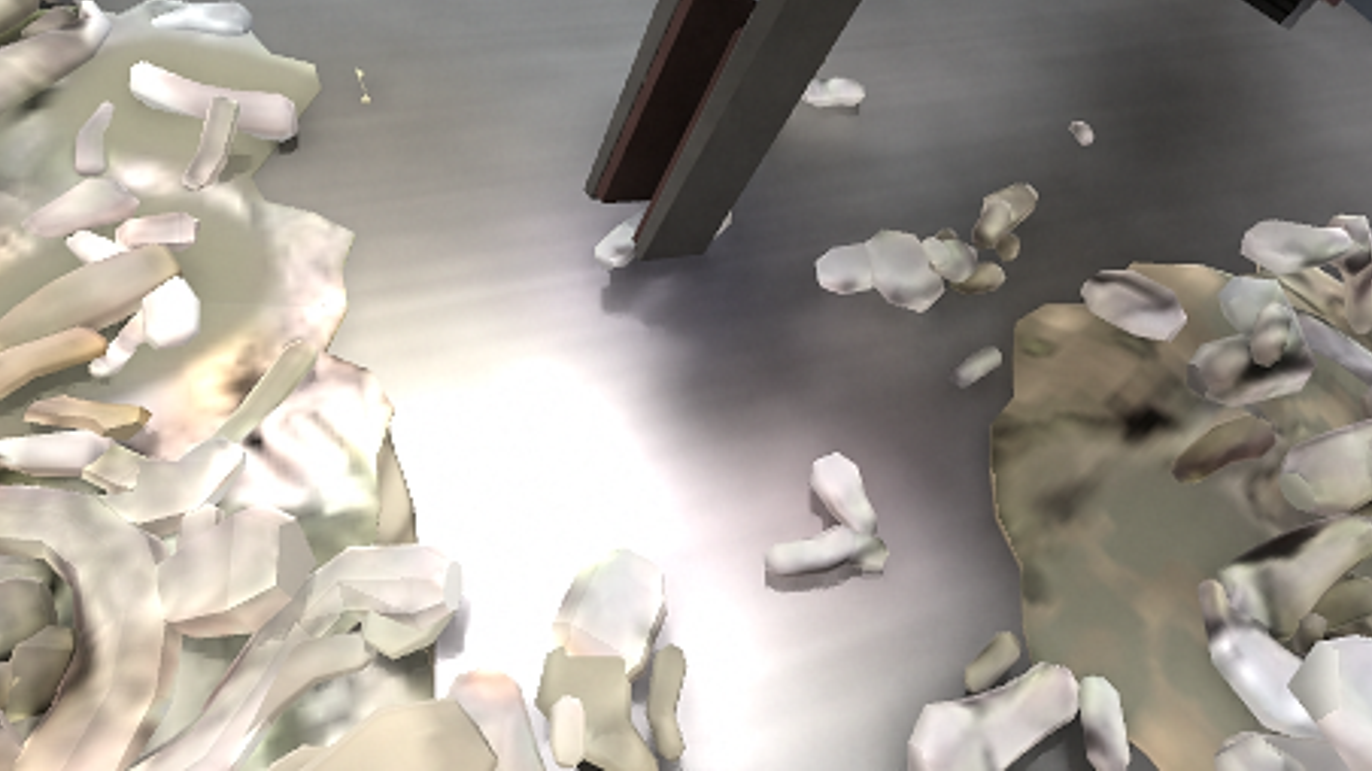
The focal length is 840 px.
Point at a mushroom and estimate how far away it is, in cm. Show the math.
Pixel: (617, 596)
Opposite edges: (546, 654), (649, 660)
Apparent span = sqrt((649 - 546)**2 + (660 - 654)**2) = 103 px
Real span ~ 1.7 cm
Distance = focal length * real span / apparent span = 840 * 1.7 / 103 = 13.9 cm
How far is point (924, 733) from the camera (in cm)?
14.4
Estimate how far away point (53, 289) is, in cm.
16.5
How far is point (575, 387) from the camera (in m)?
0.185
